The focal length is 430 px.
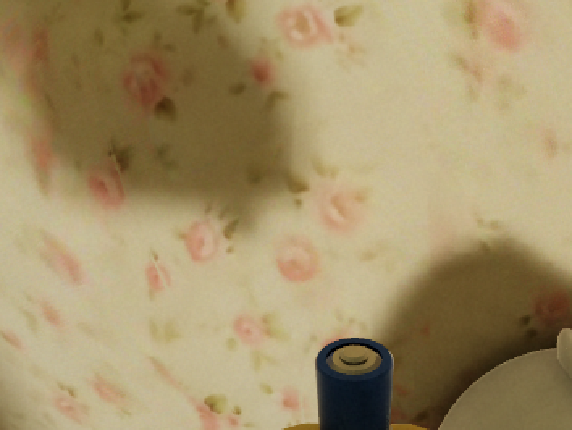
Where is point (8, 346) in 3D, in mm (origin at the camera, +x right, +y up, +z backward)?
(-163, -70, -207)

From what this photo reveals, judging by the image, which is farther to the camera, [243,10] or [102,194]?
[102,194]

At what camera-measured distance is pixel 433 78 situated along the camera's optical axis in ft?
0.464

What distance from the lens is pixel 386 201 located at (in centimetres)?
15.4

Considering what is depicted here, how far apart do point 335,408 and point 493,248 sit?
111 millimetres

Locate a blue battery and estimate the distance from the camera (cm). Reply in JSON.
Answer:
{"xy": [362, 395], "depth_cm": 6.6}

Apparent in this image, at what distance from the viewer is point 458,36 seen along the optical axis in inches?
5.36

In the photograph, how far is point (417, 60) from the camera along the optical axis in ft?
0.463

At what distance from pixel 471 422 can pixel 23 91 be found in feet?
0.772

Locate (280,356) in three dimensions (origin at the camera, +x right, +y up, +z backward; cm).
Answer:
(-0.3, -5.9, -17.5)

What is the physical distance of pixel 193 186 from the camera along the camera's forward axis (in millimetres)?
165

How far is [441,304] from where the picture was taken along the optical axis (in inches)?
6.29

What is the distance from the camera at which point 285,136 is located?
0.510ft

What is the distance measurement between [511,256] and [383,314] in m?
0.056

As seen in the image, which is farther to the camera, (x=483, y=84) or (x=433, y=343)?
(x=433, y=343)

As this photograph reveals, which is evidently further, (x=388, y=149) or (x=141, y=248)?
(x=141, y=248)

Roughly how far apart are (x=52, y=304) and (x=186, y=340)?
2.96 inches

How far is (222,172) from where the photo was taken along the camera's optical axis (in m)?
0.162
